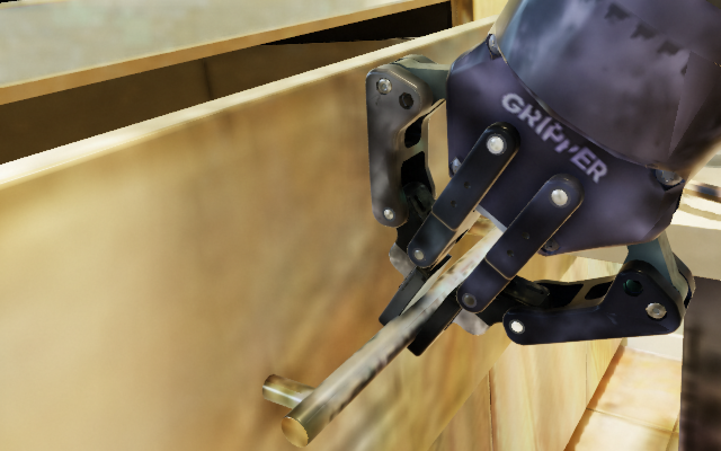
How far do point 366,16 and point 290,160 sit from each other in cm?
33.3

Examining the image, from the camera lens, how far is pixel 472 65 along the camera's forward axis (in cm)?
20.8

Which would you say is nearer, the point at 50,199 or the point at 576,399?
the point at 50,199

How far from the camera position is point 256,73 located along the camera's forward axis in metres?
0.779

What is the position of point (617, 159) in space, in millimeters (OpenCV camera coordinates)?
(75, -19, 192)

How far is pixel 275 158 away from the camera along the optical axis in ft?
0.742

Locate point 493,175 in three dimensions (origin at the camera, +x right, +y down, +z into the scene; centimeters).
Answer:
(4.3, -1.6, 21.1)

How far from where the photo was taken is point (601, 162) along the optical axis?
0.641ft

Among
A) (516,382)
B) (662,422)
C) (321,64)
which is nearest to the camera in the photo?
(321,64)

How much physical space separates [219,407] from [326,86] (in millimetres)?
120

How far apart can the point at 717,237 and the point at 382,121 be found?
0.729 ft

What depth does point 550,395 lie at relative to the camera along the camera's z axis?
1.020 m

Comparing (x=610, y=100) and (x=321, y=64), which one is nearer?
(x=610, y=100)

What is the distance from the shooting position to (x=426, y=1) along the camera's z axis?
0.606m

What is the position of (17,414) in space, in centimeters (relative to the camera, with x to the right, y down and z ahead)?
(-8.4, 4.6, 16.0)

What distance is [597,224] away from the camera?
20.3cm

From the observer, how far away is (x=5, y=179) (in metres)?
0.152

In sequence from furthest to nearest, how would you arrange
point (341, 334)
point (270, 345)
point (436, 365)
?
1. point (436, 365)
2. point (341, 334)
3. point (270, 345)

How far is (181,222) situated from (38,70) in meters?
0.150

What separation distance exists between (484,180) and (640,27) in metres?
0.073

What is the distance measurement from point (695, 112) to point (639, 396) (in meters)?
1.419

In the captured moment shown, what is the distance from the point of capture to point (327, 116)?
24.7 centimetres

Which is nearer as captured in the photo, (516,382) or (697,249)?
(697,249)
